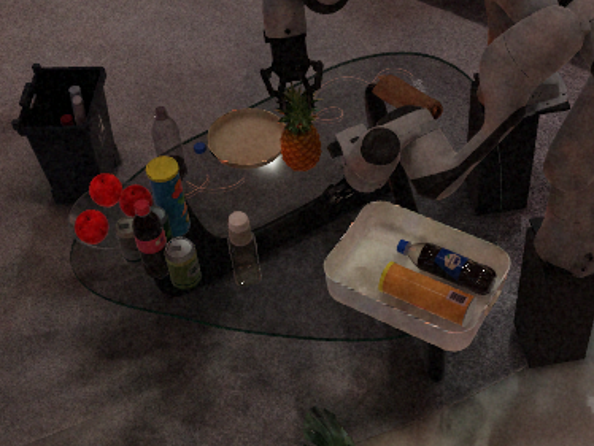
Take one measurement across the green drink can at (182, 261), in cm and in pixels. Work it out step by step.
Real span ≈ 11.8 cm
Edges: (176, 238), (189, 288)
Apparent span = sqrt((189 - 176)^2 + (288 - 238)^2) = 52 px
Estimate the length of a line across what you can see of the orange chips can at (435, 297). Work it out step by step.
Real span ≈ 19.9 cm
Edges: (385, 276), (473, 313)
Apparent span = sqrt((473 - 385)^2 + (313 - 276)^2) = 95 px
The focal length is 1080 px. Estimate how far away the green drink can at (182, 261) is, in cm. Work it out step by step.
Depth = focal length * real span / apparent span = 1080 * 11.8 / 52 = 245.1 cm
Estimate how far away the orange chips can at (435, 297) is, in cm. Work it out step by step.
Depth = focal length * real span / apparent span = 1080 * 19.9 / 95 = 226.2 cm
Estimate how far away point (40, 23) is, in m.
3.626
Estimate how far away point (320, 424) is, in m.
1.851
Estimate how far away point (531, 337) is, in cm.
257.3
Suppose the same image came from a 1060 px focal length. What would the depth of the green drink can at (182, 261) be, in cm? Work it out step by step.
Depth = focal length * real span / apparent span = 1060 * 11.8 / 52 = 240.5 cm
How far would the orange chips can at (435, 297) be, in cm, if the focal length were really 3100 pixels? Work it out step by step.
Depth = focal length * real span / apparent span = 3100 * 19.9 / 95 = 649.4 cm
